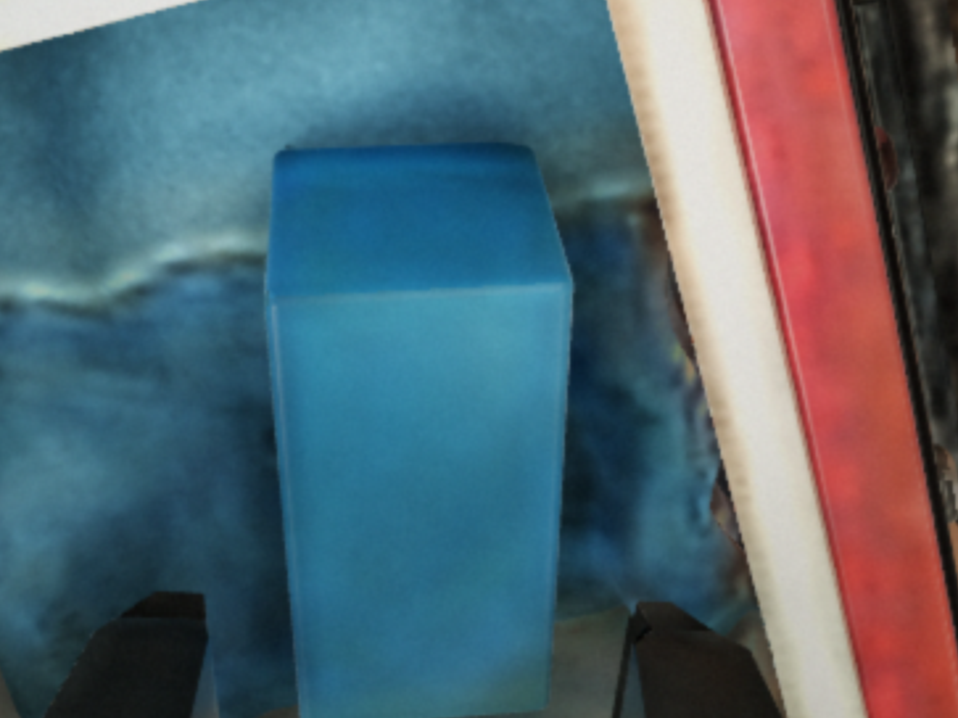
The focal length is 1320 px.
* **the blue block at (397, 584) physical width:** 0.028 m
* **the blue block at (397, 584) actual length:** 0.064 m
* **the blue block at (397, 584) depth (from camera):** 0.138 m
